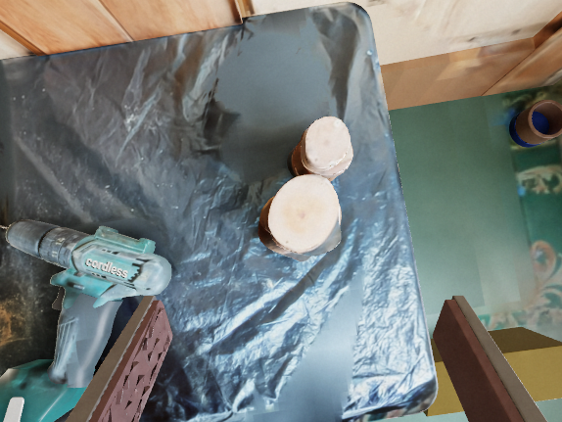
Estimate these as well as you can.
Jaw opening for the large wooden disc seen at (316, 217)? No need to be exact. Answer in a sentence.
The width across the large wooden disc seen at (316, 217) works out to 8 cm.
will need to grip the small wooden disc seen at (317, 142), how wide is it
No need to be exact. Answer in a sentence.
Edge to edge, the small wooden disc seen at (317, 142) spans 5 cm.
Measure how far the large wooden disc seen at (316, 217) and the small wooden disc seen at (317, 142) are from each other. No need to be exact. Reply in plain English.
Straight-line distance, the large wooden disc seen at (316, 217) to the small wooden disc seen at (317, 142): 8 cm.
